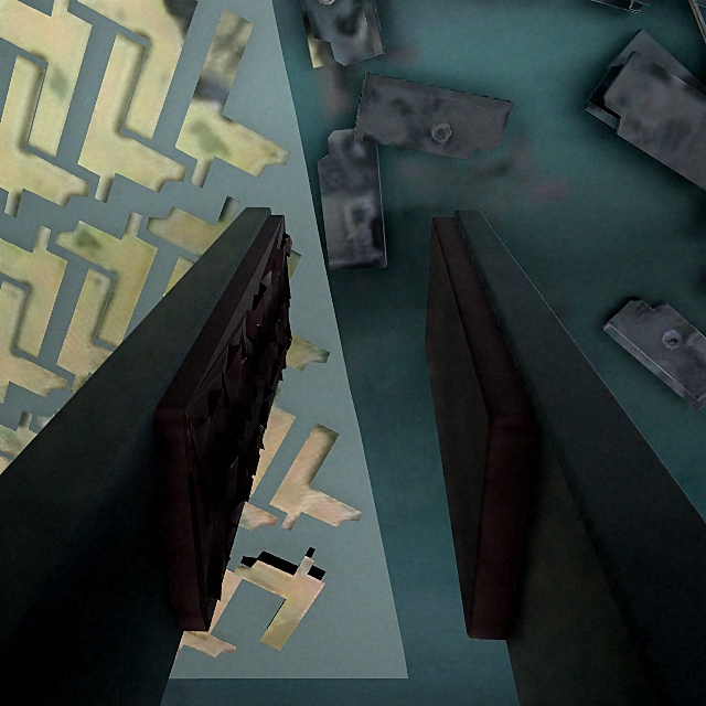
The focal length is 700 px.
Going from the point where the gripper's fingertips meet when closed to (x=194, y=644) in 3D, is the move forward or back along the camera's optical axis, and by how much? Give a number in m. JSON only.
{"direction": "forward", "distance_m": 0.055}

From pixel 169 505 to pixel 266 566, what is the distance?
0.299ft

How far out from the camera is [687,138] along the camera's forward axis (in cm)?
8.9

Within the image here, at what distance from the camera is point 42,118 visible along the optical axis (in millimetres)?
108

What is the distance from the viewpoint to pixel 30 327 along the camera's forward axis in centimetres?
12.4

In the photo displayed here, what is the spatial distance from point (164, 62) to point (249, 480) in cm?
6.8

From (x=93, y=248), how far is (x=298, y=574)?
7.0 cm

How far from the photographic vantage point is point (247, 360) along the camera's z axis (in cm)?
6.6

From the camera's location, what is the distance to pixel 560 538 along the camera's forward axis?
3.8 centimetres

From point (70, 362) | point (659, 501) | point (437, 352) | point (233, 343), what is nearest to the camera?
point (659, 501)

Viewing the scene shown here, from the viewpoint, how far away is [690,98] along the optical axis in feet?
0.285

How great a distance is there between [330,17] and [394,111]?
0.015 m

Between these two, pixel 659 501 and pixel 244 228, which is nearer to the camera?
pixel 659 501

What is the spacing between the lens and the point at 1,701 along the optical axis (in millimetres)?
27

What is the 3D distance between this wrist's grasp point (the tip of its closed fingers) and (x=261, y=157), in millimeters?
26

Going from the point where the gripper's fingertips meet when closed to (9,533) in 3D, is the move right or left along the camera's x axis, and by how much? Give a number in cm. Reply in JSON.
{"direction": "left", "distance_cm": 1.8}

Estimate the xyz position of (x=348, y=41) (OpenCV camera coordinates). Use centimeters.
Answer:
(-0.1, -4.2, 9.4)

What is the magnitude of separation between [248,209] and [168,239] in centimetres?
2.6

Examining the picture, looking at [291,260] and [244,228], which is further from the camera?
[291,260]

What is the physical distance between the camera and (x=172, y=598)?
0.050m

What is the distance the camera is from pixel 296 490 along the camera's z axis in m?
0.131

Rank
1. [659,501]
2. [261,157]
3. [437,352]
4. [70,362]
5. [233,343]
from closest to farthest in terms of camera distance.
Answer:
1. [659,501]
2. [233,343]
3. [437,352]
4. [261,157]
5. [70,362]

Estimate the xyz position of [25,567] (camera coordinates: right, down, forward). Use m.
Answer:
(-0.015, 0.010, 0.031)

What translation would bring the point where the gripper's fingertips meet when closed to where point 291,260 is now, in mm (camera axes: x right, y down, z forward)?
(-11, -5, 14)

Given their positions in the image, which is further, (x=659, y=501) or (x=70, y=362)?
(x=70, y=362)

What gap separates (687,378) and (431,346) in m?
0.048

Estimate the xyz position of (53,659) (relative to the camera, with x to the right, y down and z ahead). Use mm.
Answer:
(-13, 14, 31)
